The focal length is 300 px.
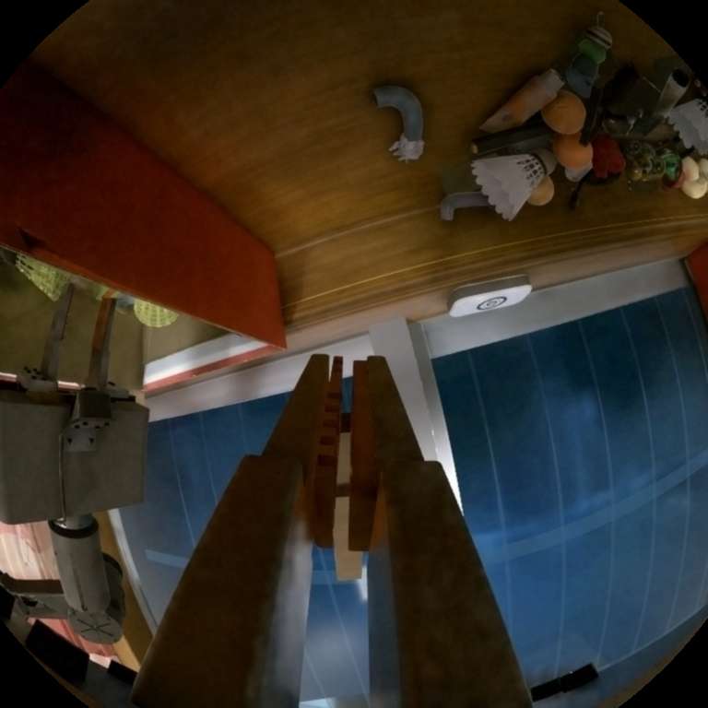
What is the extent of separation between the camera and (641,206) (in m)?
0.228

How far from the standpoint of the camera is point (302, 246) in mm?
327

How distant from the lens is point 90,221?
0.103 metres

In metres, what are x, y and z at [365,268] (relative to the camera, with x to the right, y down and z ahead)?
(0.012, -0.087, 0.303)

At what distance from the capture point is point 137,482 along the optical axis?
0.189 m

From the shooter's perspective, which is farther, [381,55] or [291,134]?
[291,134]

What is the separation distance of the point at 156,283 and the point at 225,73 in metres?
0.136

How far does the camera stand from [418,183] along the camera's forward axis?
0.256m

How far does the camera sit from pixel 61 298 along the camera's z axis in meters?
0.137

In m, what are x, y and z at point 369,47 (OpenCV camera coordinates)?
(0.009, -0.184, 0.116)

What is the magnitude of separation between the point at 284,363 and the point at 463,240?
0.262 meters

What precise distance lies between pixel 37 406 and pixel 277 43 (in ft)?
0.838

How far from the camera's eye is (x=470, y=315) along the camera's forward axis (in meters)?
0.379

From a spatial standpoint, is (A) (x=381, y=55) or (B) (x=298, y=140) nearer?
(A) (x=381, y=55)

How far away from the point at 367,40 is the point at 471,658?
0.227 metres

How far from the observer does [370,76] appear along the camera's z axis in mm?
139

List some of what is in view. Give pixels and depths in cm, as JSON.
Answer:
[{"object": "orange ball", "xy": [566, 117], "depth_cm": 13.6}, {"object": "toy", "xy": [637, 163], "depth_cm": 16.8}, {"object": "white shuttlecock", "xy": [508, 188], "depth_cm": 19.8}]

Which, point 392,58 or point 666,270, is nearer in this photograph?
point 392,58
